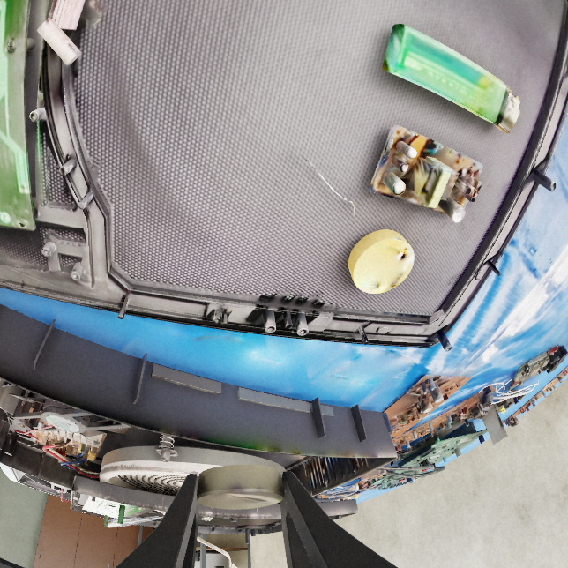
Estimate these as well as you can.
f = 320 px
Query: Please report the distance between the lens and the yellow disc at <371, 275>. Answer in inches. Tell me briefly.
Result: Relative to the camera, the yellow disc at <371, 275> sits at a depth of 7.2 in.
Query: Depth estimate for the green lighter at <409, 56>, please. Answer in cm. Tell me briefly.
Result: The camera is separated from the green lighter at <409, 56> by 10.6 cm.
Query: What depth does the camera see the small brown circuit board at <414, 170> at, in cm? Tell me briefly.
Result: The small brown circuit board at <414, 170> has a depth from the camera of 14.8 cm.
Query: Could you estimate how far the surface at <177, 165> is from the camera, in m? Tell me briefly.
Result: Relative to the camera, the surface at <177, 165> sits at a depth of 0.136 m.
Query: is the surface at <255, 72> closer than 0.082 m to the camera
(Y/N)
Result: N
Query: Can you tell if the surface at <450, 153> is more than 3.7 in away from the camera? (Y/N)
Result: Y
